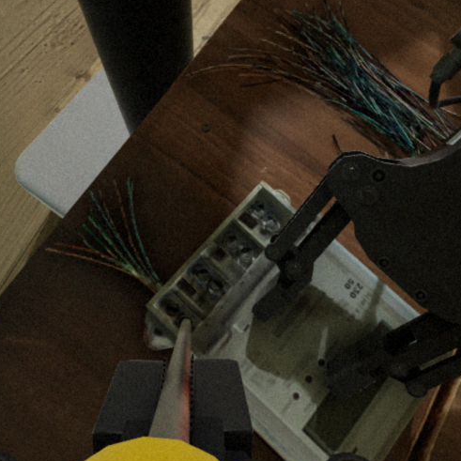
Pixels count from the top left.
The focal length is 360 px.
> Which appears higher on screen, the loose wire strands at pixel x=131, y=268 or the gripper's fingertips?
In the 2D image, the loose wire strands at pixel x=131, y=268 appears higher than the gripper's fingertips.
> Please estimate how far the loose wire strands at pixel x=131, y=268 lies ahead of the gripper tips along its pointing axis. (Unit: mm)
Roughly 131 mm ahead of the tips.
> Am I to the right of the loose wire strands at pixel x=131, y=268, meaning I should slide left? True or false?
true
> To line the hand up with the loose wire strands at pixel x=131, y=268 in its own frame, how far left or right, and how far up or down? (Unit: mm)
Move 34 mm left and 30 mm down.
